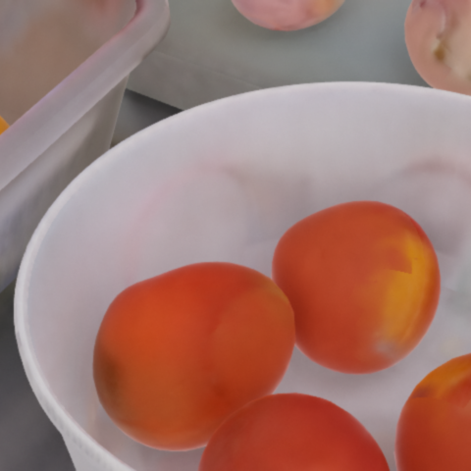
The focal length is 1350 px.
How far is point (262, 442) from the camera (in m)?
0.355
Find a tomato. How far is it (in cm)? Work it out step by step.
Position in the image: (380, 266)
Edges: (331, 206), (389, 366)
Size in the image = sqrt((389 - 331)**2 + (366 - 206)**2) = 170 px
Actual size ~ 5.4 cm
Distance = focal length * actual size / size in the image = 1350 * 5.4 / 170 = 42.9 cm
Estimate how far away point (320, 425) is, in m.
0.360
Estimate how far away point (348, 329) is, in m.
0.417
